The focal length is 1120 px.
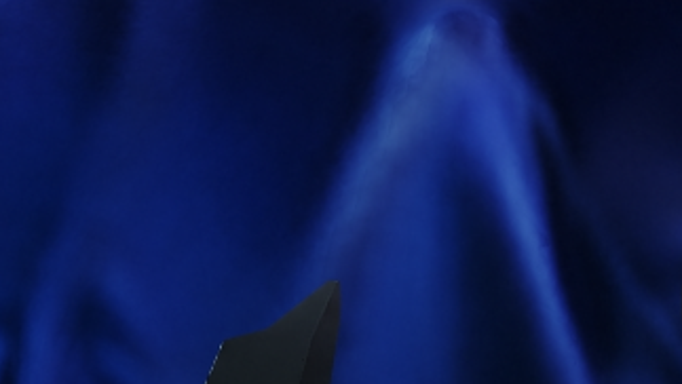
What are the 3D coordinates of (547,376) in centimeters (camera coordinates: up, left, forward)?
(-3.8, -4.2, 22.8)

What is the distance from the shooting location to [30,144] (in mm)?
294

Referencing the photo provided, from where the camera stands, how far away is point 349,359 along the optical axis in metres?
0.233

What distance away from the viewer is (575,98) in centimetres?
24.7

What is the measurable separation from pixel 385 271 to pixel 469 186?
25 mm

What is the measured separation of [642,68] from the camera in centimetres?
25.6

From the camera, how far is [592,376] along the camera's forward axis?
0.230m

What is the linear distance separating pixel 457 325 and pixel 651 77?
0.080m

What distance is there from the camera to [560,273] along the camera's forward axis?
234 millimetres

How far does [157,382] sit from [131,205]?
0.141 ft

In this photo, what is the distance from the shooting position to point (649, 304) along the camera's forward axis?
0.245 meters

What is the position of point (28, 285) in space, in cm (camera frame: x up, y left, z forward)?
(-2.2, 7.6, 28.8)

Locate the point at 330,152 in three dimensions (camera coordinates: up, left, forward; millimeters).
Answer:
(9, 2, 250)

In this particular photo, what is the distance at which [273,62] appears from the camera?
272 millimetres

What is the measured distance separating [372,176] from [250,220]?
32 mm

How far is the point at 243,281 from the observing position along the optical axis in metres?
0.253

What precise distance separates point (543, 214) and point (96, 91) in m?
0.122
